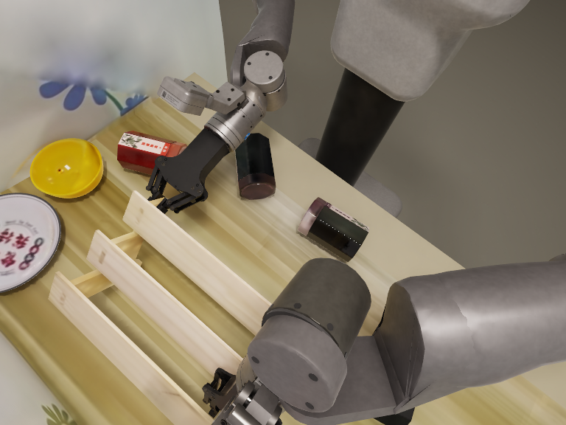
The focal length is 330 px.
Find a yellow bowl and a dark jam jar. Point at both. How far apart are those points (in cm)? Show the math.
Yellow bowl: pixel (54, 176), depth ≈ 63.1 cm
Dark jam jar: pixel (256, 153), depth ≈ 62.4 cm
Gap across the image ≈ 39.0 cm
Depth gap = 63.1 − 62.4 = 0.7 cm
Total distance = √(gap across the image² + depth gap²) = √(39.0² + 0.7²) = 39.0 cm
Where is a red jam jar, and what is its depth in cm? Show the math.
Position in the image: (136, 147)
Edge pixels: (140, 171), (149, 135)
Span in pixels = √((149 − 140)² + (171 − 135)²) = 37 px
Actual span ≈ 7.2 cm
Distance = focal length × actual span / span in pixels = 330 × 7.2 / 37 = 64.2 cm
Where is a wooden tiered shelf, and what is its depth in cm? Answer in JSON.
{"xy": [129, 361], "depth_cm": 40.5}
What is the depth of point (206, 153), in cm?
47.5
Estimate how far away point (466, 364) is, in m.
0.178
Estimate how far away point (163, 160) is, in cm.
47.7
